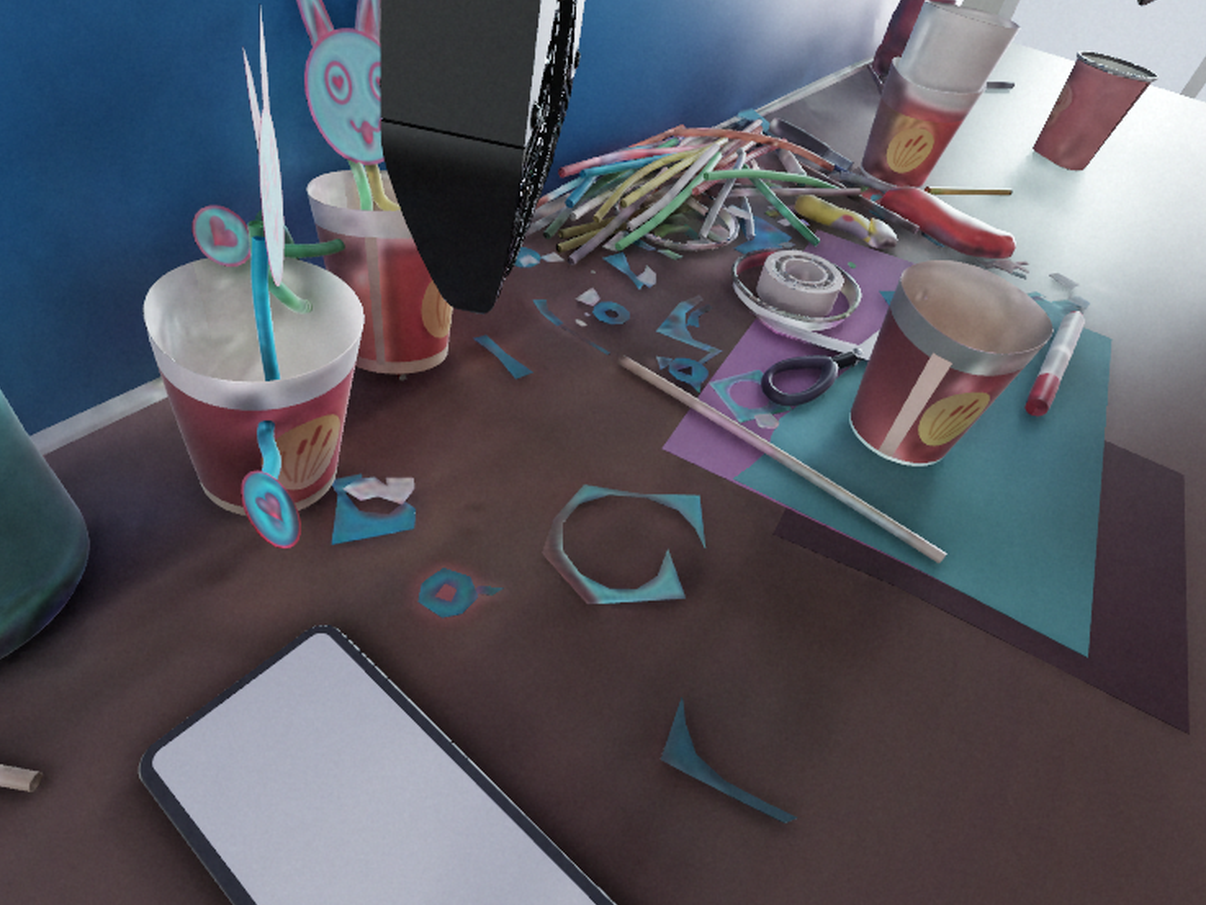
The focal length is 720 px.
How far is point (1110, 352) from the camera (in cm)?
48.4
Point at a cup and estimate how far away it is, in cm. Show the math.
Position in the image: (252, 414)
Opposite edges: (144, 320), (310, 263)
Size in pixels = sqrt((310 - 144)^2 + (320 - 263)^2) = 176 px
Real size ≈ 6.5 cm
Depth = focal length * real size / size in pixels = 720 * 6.5 / 176 = 26.6 cm
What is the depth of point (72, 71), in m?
0.26
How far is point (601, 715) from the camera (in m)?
0.27
